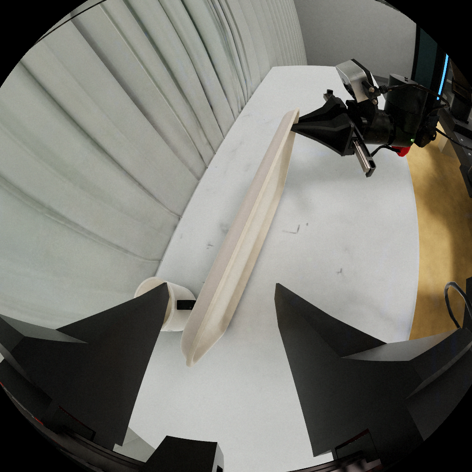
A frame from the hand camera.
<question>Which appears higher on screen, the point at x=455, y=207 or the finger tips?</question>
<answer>The point at x=455, y=207</answer>
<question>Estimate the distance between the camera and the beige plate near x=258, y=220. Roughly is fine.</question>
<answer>Around 28 cm</answer>
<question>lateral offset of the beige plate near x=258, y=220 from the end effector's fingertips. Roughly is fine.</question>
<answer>Right: 4 cm</answer>
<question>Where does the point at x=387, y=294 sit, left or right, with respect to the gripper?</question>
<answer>Right</answer>
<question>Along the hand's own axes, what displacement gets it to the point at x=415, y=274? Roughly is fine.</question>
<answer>Right: 33 cm, down: 8 cm, forward: 12 cm</answer>
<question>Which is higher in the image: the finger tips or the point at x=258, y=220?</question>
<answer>The point at x=258, y=220</answer>
